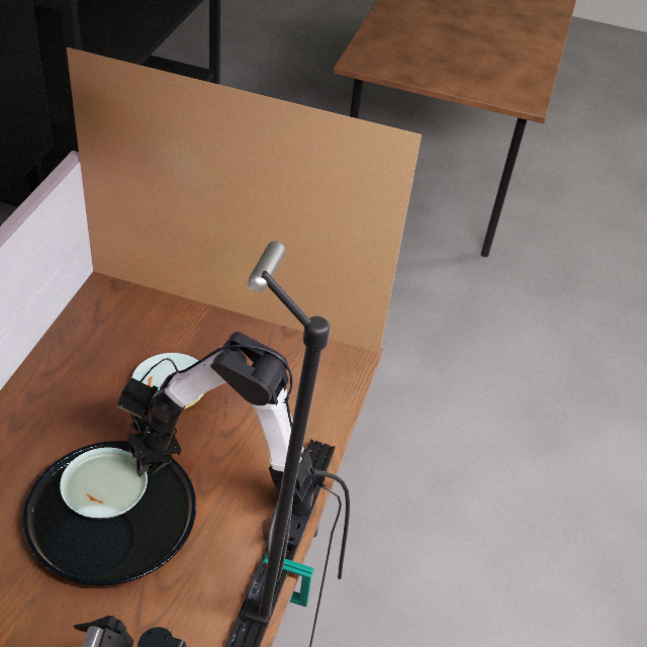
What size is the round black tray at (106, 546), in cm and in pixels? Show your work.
Actual span ≈ 35.7 cm
Opposite edges: (23, 513), (195, 513)
Apparent span = 195 - 23 = 172 px
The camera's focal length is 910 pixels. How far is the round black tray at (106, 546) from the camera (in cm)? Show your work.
Distance = focal length * actual span / apparent span = 910 * 35.7 / 172 = 188.9 cm
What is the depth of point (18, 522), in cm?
190.8
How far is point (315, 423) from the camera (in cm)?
216.8
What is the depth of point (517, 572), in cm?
278.4
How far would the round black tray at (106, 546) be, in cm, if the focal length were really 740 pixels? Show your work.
Distance = focal length * actual span / apparent span = 740 * 35.7 / 172 = 153.6 cm
